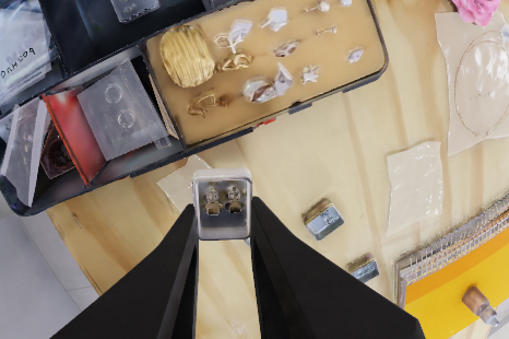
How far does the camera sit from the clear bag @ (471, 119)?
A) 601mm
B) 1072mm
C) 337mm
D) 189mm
D
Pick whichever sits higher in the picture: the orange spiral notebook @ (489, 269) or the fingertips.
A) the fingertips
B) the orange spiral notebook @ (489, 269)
A
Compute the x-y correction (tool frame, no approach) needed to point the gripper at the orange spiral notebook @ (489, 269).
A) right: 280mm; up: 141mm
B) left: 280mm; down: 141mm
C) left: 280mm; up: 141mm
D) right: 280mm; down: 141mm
D
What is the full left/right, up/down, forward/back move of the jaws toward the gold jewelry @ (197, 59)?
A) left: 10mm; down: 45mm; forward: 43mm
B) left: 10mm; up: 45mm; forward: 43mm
B
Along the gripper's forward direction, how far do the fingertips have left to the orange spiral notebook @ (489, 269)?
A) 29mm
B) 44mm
A
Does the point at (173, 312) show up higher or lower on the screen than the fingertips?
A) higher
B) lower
B
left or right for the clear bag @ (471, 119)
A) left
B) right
B
